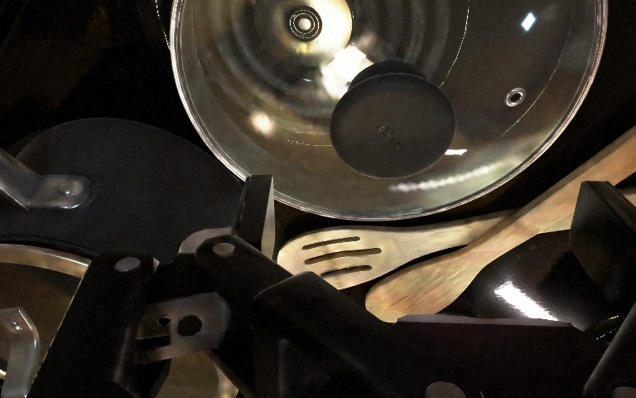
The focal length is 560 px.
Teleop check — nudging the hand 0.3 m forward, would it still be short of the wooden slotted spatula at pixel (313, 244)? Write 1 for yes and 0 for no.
0
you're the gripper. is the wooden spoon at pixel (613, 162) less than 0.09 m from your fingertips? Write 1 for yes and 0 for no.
0
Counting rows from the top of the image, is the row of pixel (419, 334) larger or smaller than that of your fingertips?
larger
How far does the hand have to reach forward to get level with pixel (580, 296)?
0.191 m
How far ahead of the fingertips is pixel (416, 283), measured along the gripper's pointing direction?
0.187 m
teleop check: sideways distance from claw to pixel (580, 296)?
right: 0.167 m
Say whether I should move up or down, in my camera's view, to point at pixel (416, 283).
down
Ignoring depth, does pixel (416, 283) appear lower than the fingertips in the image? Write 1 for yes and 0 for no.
1
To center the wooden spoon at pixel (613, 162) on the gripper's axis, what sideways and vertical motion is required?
right: 0.137 m / down: 0.050 m
